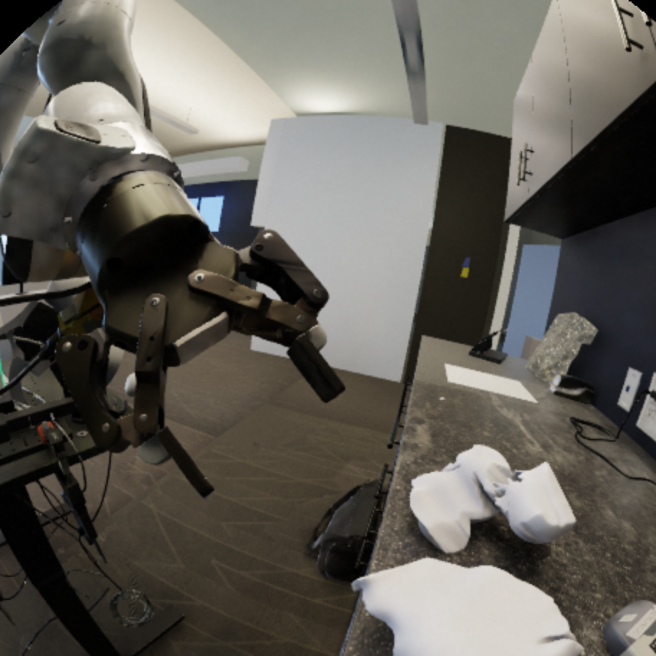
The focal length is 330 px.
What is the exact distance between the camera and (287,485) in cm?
158.0

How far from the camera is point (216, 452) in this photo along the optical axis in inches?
70.84

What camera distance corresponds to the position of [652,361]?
1.766 feet

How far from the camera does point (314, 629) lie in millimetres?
742

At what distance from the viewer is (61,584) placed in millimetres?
366

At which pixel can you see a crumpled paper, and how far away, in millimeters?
(537, 505), 201 millimeters

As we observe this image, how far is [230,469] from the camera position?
164.8 cm

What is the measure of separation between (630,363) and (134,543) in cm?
188.5

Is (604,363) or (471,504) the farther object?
(604,363)

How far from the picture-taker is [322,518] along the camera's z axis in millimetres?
1330

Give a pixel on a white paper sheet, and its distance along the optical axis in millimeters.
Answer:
[463,376], 896 millimeters

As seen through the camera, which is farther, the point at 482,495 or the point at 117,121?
the point at 482,495

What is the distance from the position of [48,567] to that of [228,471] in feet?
4.344

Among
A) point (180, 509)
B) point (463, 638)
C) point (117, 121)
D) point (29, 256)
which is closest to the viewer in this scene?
point (463, 638)

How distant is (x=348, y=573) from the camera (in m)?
0.954

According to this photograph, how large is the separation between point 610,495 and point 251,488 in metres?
1.573

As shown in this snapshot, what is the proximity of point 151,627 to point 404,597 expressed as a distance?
1.092 metres

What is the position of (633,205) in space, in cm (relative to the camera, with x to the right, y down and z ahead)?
(88.9, -42.2, 62.7)

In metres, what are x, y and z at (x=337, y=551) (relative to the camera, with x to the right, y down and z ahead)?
(0.025, 0.791, 0.969)
